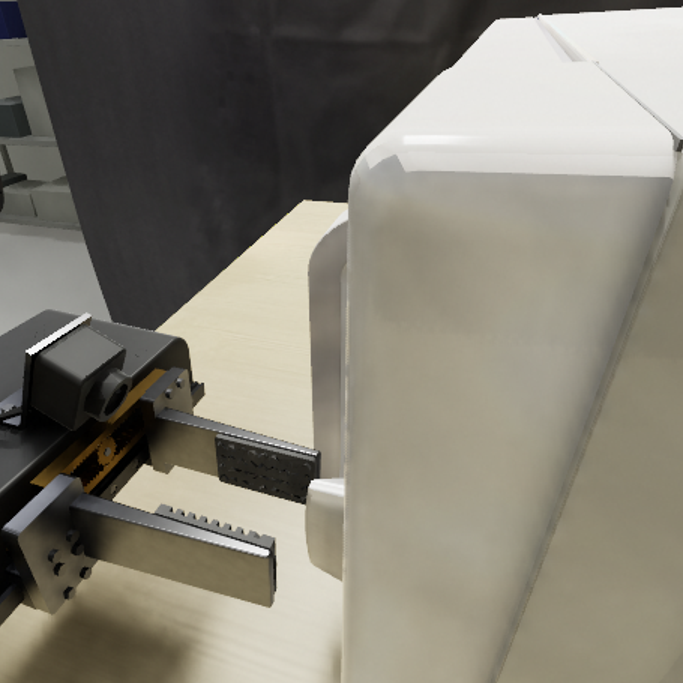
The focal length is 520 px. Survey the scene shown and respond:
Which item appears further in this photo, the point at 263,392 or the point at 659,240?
the point at 263,392

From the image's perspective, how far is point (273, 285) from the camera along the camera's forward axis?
2.031 feet

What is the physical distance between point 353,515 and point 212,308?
50.3cm

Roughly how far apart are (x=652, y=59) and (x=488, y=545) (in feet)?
0.353

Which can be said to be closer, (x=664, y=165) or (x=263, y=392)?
(x=664, y=165)

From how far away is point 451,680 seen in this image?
0.360ft

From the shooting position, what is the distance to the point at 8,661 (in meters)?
0.234

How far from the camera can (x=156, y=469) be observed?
20.2 cm

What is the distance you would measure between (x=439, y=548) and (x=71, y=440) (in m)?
0.132

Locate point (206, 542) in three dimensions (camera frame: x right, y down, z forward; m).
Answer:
(-0.039, 0.058, 0.140)

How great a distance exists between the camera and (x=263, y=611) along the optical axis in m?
0.266

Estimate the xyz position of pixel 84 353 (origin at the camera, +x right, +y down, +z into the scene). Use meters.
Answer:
(-0.080, 0.004, 0.152)

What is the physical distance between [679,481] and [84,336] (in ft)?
0.503

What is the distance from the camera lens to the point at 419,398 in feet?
0.245

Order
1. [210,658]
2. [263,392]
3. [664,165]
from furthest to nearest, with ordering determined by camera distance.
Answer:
[263,392]
[210,658]
[664,165]

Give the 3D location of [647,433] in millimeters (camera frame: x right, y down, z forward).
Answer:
(35, 11, 65)

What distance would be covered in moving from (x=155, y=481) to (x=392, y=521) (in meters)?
0.299

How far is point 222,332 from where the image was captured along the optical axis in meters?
0.523

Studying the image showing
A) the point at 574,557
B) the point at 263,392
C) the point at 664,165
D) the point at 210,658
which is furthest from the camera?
the point at 263,392

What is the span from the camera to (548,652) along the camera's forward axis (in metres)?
0.090

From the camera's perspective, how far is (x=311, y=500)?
150mm

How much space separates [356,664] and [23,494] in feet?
0.359

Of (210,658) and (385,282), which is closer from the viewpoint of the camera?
(385,282)
